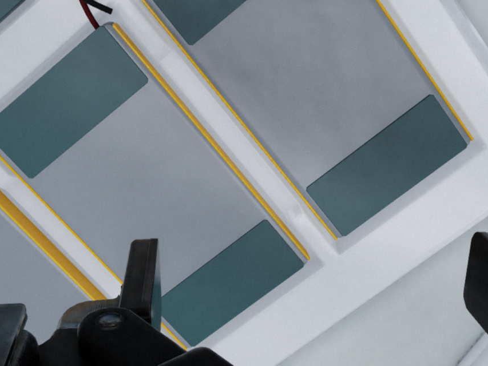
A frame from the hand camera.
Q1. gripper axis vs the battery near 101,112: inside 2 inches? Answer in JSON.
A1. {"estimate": false}

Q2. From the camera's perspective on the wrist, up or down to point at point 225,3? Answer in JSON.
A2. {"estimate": "up"}

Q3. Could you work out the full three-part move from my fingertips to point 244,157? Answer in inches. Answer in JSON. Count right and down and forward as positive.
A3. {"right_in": -0.4, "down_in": -0.2, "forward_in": 2.8}

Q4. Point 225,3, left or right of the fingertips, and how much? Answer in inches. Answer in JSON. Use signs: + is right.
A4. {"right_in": -0.8}

